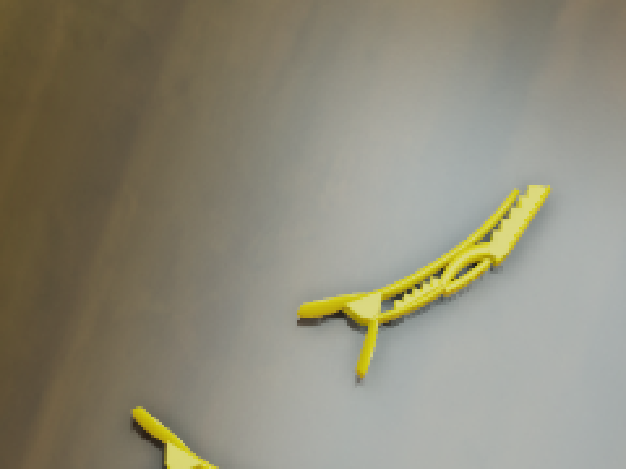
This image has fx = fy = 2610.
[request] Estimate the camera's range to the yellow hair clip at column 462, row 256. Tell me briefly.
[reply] I'd say 42.0 inches.
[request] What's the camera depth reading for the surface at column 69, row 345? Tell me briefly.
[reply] Its depth is about 41.9 inches.
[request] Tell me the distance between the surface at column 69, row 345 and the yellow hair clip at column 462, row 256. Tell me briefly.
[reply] Roughly 6.5 inches in a straight line.
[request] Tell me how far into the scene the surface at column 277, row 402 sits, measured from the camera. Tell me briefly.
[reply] I'd say 41.7 inches.
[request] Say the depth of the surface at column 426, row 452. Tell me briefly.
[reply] Its depth is about 41.6 inches.
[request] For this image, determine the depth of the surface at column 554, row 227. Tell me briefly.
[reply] Roughly 42.6 inches from the viewpoint.
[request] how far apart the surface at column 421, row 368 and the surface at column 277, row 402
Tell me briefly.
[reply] I'd say 2.4 inches.
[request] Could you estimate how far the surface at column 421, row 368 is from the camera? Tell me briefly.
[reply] It's roughly 41.9 inches from the lens.
